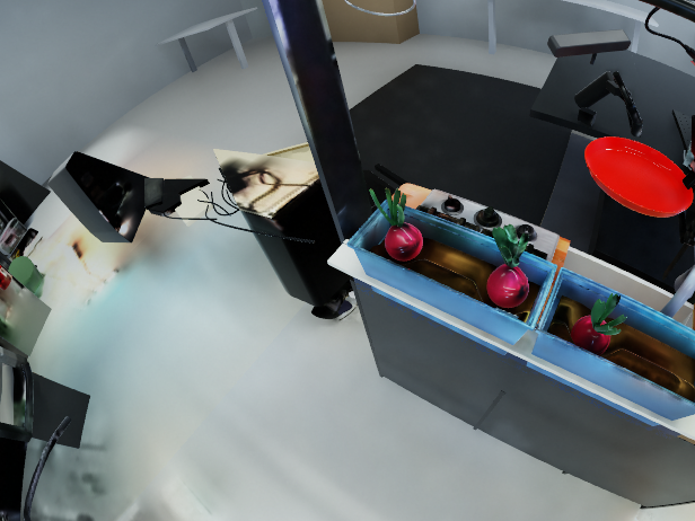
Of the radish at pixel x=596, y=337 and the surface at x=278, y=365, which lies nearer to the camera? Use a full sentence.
Of the two, the radish at pixel x=596, y=337 and the surface at x=278, y=365, the one nearest the camera is the radish at pixel x=596, y=337.

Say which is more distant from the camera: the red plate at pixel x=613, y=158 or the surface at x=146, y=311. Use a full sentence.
From the camera's viewpoint, the farther of the red plate at pixel x=613, y=158 and the surface at x=146, y=311 is the surface at x=146, y=311.

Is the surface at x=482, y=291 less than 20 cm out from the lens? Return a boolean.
False

